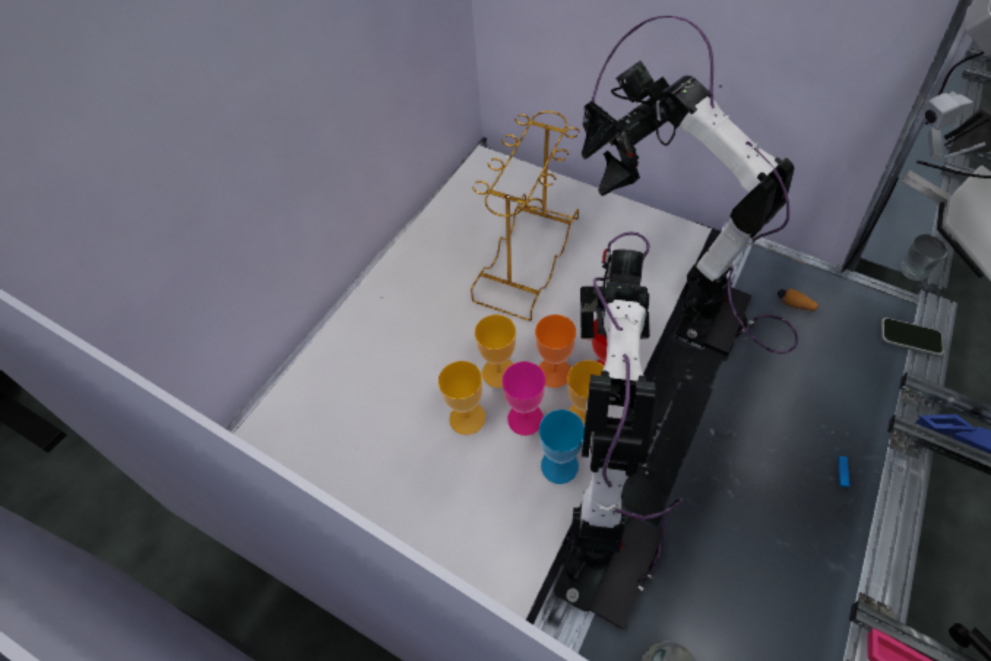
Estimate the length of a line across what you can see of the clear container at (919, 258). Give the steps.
True size ≈ 11.7 cm
Opposite edges: (904, 275), (938, 238)
Size in the image = √((938 - 904)² + (275 - 238)²) = 50 px
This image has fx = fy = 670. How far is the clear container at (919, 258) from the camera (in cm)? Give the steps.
Depth = focal length × true size / size in the image = 670 × 11.7 / 50 = 156.8 cm
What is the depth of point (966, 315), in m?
2.518
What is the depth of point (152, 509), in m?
2.006
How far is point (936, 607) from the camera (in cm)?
188.9
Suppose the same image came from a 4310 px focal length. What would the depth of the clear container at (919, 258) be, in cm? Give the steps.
Depth = focal length × true size / size in the image = 4310 × 11.7 / 50 = 1008.5 cm
